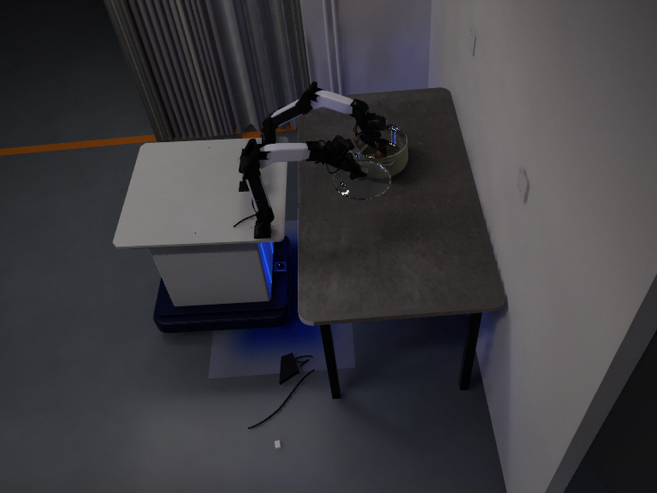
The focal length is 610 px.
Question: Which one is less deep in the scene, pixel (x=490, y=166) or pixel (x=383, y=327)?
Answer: pixel (x=490, y=166)

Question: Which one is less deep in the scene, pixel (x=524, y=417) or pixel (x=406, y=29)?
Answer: pixel (x=524, y=417)

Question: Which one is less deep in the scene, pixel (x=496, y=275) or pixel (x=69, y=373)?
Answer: pixel (x=496, y=275)

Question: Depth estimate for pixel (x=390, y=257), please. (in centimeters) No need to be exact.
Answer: 241

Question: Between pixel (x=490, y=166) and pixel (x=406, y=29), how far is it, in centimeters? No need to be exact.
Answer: 160

